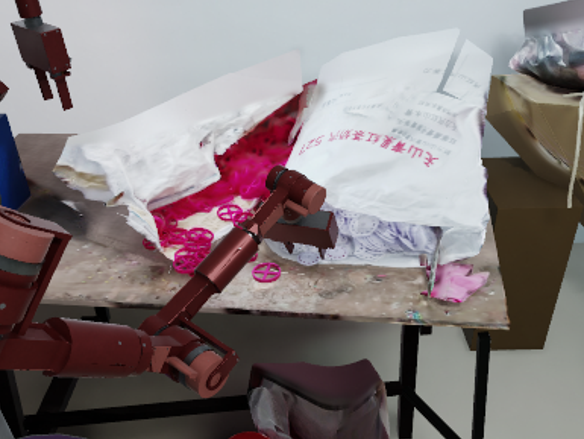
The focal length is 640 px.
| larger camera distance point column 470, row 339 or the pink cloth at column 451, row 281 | Point column 470, row 339 |
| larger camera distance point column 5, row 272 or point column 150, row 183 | Point column 150, row 183 |
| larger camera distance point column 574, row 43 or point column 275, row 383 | Point column 574, row 43 |
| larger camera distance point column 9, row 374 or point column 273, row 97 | Point column 273, row 97 |
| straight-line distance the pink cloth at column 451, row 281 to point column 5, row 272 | 93 centimeters |
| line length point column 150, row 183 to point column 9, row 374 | 62 centimeters |
